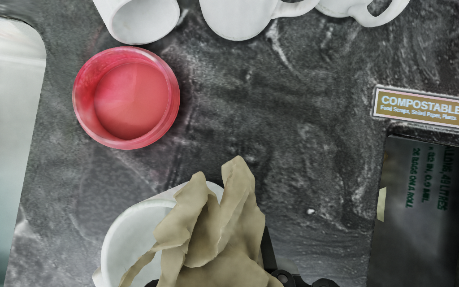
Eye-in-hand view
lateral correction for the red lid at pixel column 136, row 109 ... Left.
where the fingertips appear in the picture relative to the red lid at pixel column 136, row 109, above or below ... Below.
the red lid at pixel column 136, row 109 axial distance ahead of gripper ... 0.09 m.
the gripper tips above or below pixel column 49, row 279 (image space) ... Above.
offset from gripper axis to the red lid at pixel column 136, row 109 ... Left by 0.10 m and up by 0.08 m.
